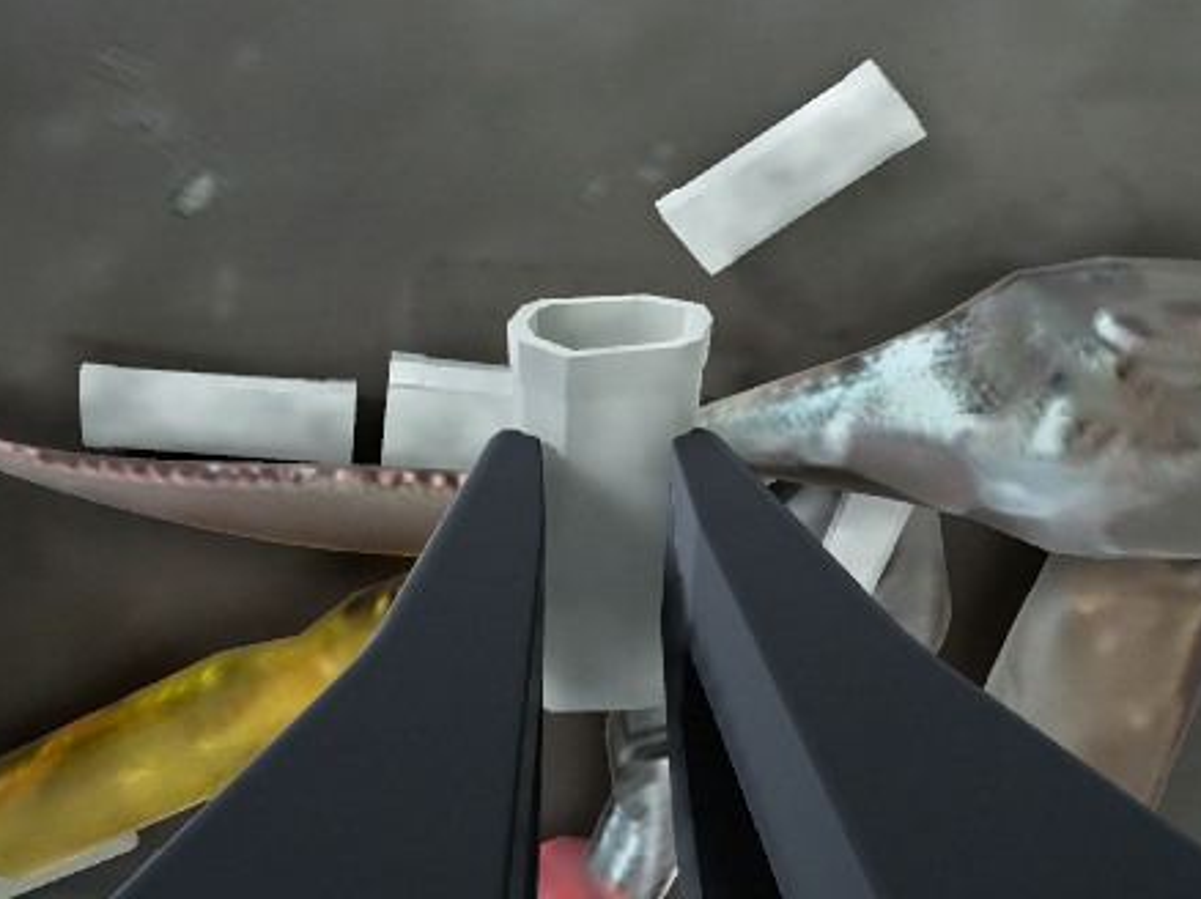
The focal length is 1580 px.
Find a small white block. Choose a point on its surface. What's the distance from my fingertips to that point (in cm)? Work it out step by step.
Where the fingertips would meet: at (600, 500), depth ≈ 10.9 cm
Small white block: at (154, 412), depth ≈ 18.7 cm
Forward = object depth − fingertip depth = 18.7 − 10.9 = 7.8 cm
Right of the fingertips ≈ -4.8 cm
Down from the fingertips ≈ 0.2 cm
Straight-line distance = √(forward² + right² + down²) = √(7.8² + (-4.8)² + 0.2²) = 9.2 cm
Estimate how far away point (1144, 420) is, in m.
0.16
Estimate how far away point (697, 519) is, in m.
0.09
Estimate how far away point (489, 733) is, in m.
0.06
